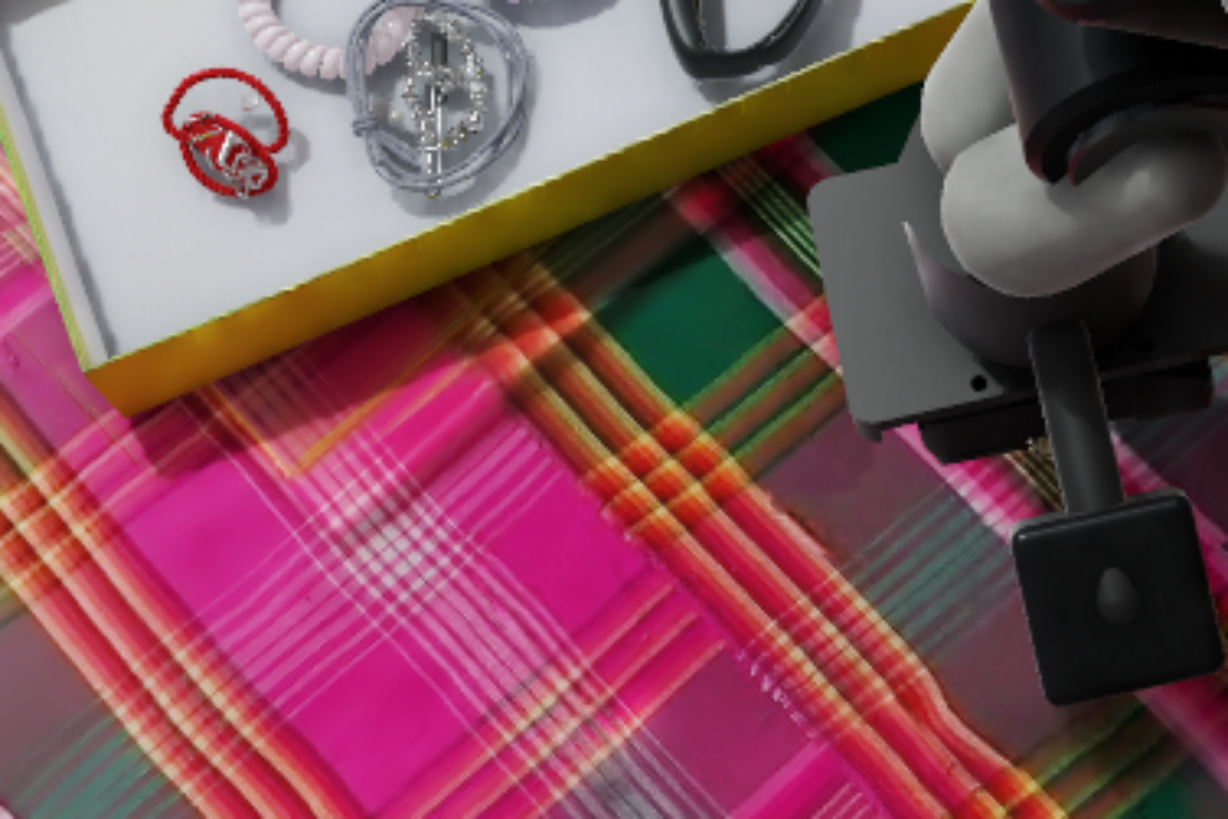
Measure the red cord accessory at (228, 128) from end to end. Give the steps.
True size ~ 3.9 cm
Endpoints: (192, 74), (269, 189)
Size in the image = sqrt((269 - 192)**2 + (189 - 74)**2) = 138 px
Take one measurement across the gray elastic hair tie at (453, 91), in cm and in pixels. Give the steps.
True size ~ 4.8 cm
Endpoints: (350, 91), (525, 91)
Size in the image = 525 - 350 = 175 px
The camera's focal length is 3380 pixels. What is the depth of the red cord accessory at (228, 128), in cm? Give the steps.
Depth = focal length * true size / size in the image = 3380 * 3.9 / 138 = 95.5 cm
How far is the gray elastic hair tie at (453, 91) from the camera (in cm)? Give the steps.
Depth = focal length * true size / size in the image = 3380 * 4.8 / 175 = 92.7 cm
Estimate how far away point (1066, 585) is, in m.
0.755
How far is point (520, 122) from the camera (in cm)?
93.8
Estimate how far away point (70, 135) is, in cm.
95.3
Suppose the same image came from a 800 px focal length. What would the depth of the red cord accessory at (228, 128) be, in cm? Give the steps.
Depth = focal length * true size / size in the image = 800 * 3.9 / 138 = 22.6 cm
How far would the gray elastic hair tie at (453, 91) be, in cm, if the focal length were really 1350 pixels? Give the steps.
Depth = focal length * true size / size in the image = 1350 * 4.8 / 175 = 37.0 cm
